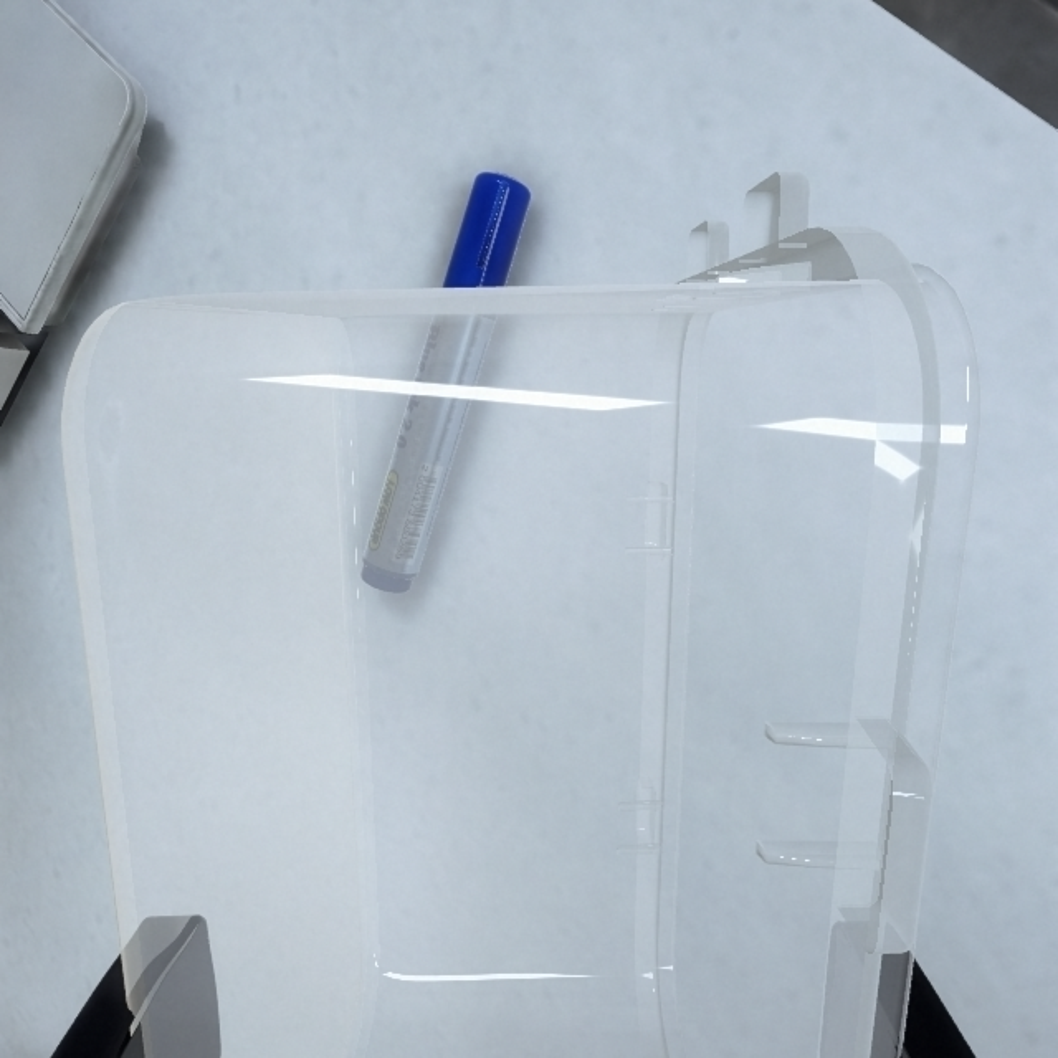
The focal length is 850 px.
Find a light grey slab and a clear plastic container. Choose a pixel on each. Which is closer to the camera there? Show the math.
Light grey slab: pixel (57, 293), depth ≈ 30.9 cm
Clear plastic container: pixel (609, 731), depth ≈ 7.5 cm
Depths: 7.5 < 30.9
Closer to the camera: clear plastic container
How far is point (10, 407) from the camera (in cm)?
34.7
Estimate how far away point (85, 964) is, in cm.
36.2
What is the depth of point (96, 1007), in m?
0.085
